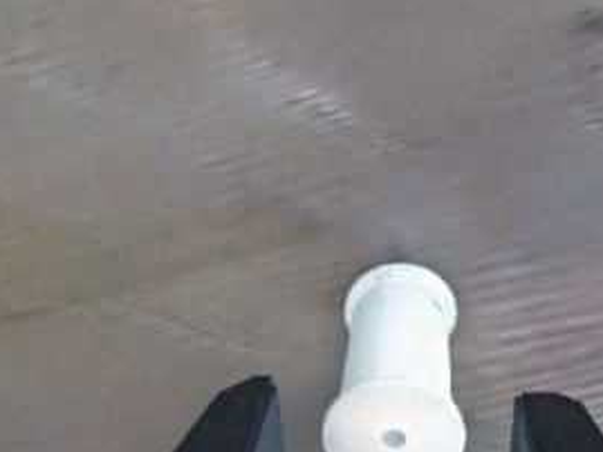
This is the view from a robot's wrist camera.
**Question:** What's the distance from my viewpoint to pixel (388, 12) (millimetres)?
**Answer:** Roughly 159 mm.

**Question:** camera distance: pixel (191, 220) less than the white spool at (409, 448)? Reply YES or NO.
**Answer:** NO

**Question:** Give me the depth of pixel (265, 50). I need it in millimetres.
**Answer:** Approximately 168 mm.

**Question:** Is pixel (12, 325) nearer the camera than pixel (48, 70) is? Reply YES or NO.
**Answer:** NO

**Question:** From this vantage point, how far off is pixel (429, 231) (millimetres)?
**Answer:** Looks like 181 mm.

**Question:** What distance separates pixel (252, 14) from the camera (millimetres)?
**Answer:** Close to 165 mm.

